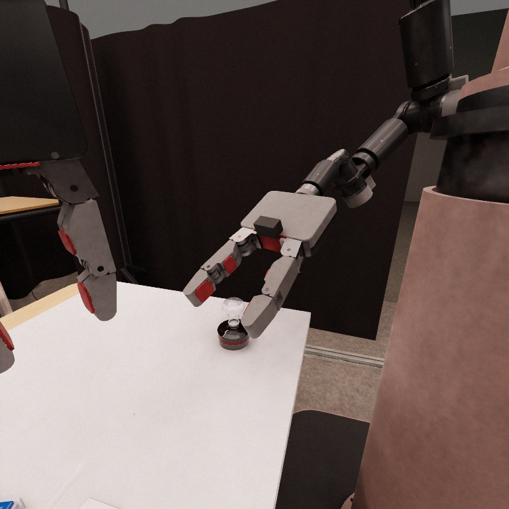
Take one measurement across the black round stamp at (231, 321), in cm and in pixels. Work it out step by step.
True size ≈ 7.1 cm
Opposite edges: (227, 298), (235, 345)
Size in the image = sqrt((235 - 227)^2 + (345 - 298)^2) = 48 px
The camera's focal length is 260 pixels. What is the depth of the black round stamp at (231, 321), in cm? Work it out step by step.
Depth = focal length * true size / size in the image = 260 * 7.1 / 48 = 38.5 cm
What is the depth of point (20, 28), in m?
0.175
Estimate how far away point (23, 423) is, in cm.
28.7
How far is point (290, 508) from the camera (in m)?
0.487
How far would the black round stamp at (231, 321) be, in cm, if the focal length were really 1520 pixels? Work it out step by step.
Depth = focal length * true size / size in the image = 1520 * 7.1 / 48 = 224.8 cm
